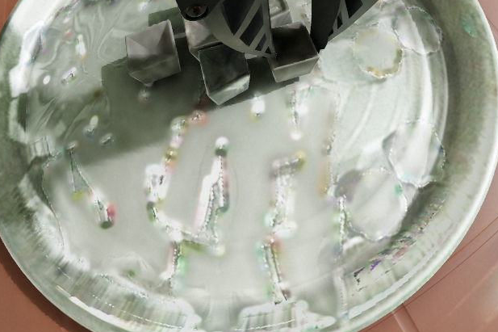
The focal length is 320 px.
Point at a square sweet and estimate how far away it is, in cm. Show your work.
Pixel: (215, 64)
Opposite edges: (219, 45), (232, 97)
Size in the image = sqrt((232 - 219)^2 + (97 - 45)^2) = 54 px
Real size ≈ 2.5 cm
Depth = focal length * real size / size in the image = 320 * 2.5 / 54 = 14.8 cm
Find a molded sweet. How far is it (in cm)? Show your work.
Pixel: (293, 42)
Opposite edges: (284, 25), (298, 76)
Size in the image = sqrt((298 - 284)^2 + (76 - 25)^2) = 53 px
Real size ≈ 2.4 cm
Depth = focal length * real size / size in the image = 320 * 2.4 / 53 = 14.5 cm
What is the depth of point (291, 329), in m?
0.10
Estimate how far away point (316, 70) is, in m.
0.15
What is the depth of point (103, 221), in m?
0.13
